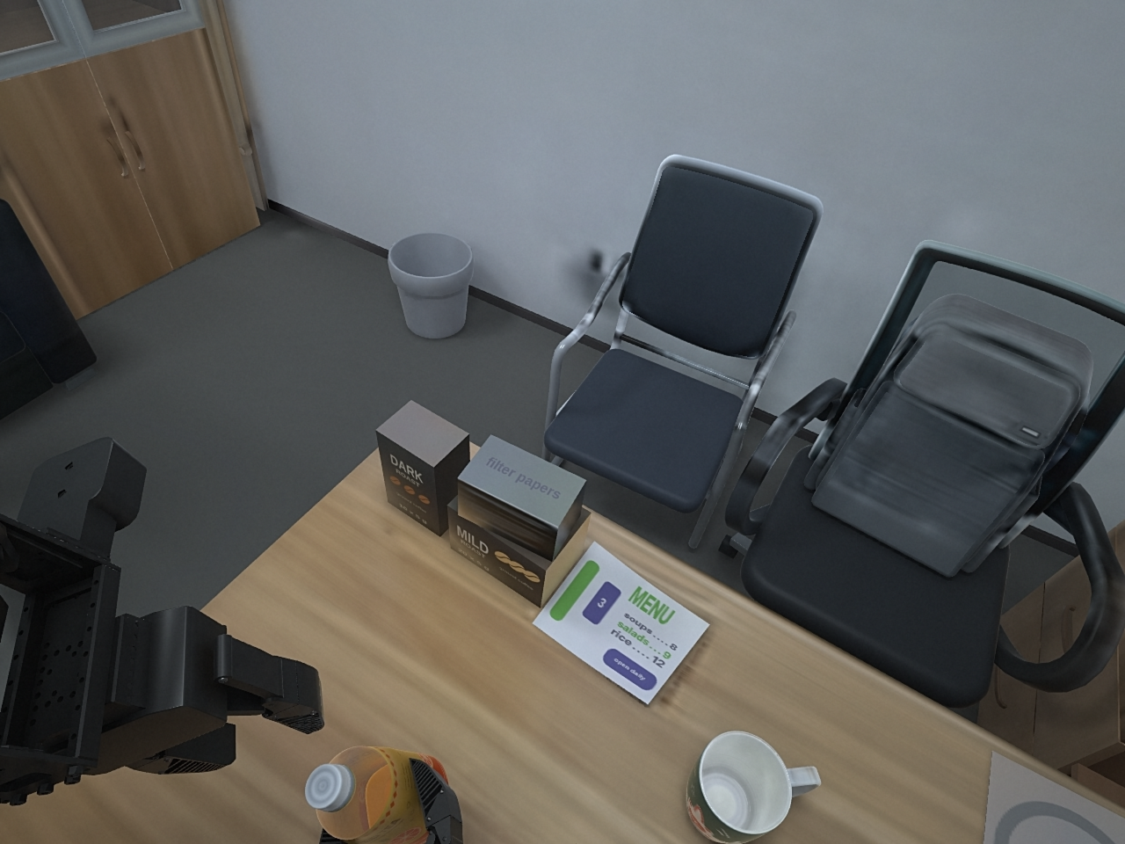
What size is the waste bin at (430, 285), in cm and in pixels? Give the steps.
Physical size ~ 36.3 cm
Edge pixels: (425, 337), (433, 231)
Apparent size = sqrt((433 - 425)**2 + (337 - 231)**2) = 106 px
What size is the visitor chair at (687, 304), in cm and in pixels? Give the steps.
Physical size ~ 78.0 cm
Edge pixels: (613, 481), (744, 171)
Apparent size = sqrt((744 - 613)**2 + (481 - 171)**2) = 337 px
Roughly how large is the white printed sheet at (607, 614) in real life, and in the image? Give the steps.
Physical size ~ 17.5 cm
Edge pixels: (563, 582), (677, 665)
Apparent size = sqrt((677 - 563)**2 + (665 - 582)**2) = 141 px
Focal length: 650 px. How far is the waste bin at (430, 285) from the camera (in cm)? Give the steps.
Distance = focal length * physical size / apparent size = 650 * 36.3 / 106 = 222.6 cm
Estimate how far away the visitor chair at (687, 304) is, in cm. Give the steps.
Distance = focal length * physical size / apparent size = 650 * 78.0 / 337 = 150.4 cm
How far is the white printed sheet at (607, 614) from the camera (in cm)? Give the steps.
Distance = focal length * physical size / apparent size = 650 * 17.5 / 141 = 80.7 cm
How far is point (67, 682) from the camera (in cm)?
29.7
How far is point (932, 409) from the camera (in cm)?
120.4
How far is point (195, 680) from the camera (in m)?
0.324
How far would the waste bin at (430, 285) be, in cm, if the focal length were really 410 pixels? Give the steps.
Distance = focal length * physical size / apparent size = 410 * 36.3 / 106 = 140.4 cm
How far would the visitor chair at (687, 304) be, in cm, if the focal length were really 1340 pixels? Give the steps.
Distance = focal length * physical size / apparent size = 1340 * 78.0 / 337 = 310.1 cm
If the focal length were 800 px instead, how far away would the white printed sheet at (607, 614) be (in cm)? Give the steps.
Distance = focal length * physical size / apparent size = 800 * 17.5 / 141 = 99.3 cm
